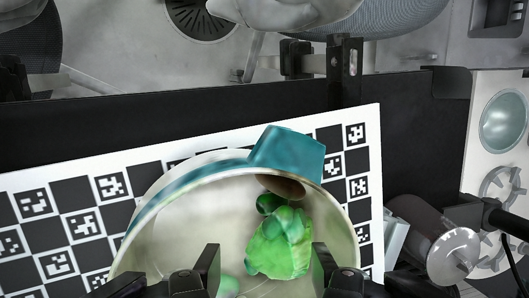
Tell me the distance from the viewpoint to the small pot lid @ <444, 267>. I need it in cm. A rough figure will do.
approx. 25 cm
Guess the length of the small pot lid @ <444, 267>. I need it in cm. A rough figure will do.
approx. 5 cm
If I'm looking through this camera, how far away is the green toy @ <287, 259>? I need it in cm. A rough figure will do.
approx. 18 cm
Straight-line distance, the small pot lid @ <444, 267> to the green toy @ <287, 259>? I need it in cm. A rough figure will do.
approx. 16 cm
